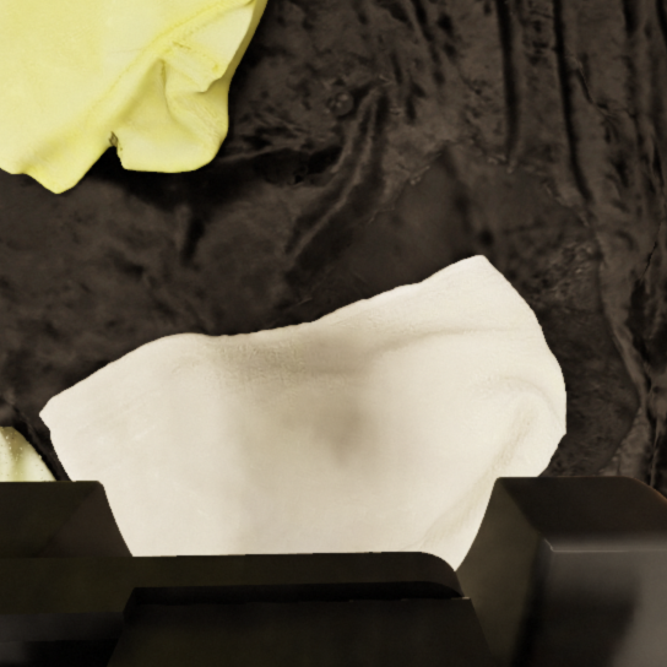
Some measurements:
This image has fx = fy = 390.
Along the camera's viewing axis, the spot at [357, 532] is 19.6 centimeters out.
The distance between the camera and the spot at [7, 228] comes out to 20.8 centimeters.
A string stretched from the spot at [478, 292] to the spot at [357, 532] would measure 13.8 centimeters.
The picture puts the spot at [213, 275] at a depth of 21.6 centimeters.
The camera sees the spot at [478, 292] at a depth of 21.2 centimeters.
The z-distance from the camera to the spot at [244, 406] is 19.5 centimeters.
